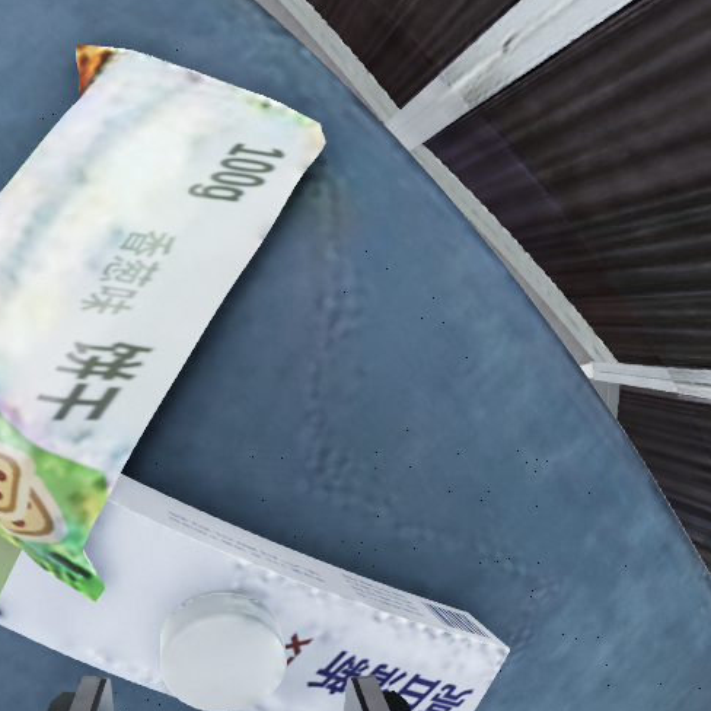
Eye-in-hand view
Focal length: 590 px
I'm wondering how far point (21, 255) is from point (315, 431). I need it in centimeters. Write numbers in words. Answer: Thirteen centimetres
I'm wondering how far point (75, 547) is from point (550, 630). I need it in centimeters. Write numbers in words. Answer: Twenty-three centimetres
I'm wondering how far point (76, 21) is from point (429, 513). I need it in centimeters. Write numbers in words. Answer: Twenty-five centimetres
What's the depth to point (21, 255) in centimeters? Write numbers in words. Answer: Fifteen centimetres
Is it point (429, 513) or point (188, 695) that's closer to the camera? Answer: Point (188, 695)
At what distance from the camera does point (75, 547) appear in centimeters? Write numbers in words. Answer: Sixteen centimetres
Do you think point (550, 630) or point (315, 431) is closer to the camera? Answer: Point (315, 431)
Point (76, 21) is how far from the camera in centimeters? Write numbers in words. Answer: Nineteen centimetres
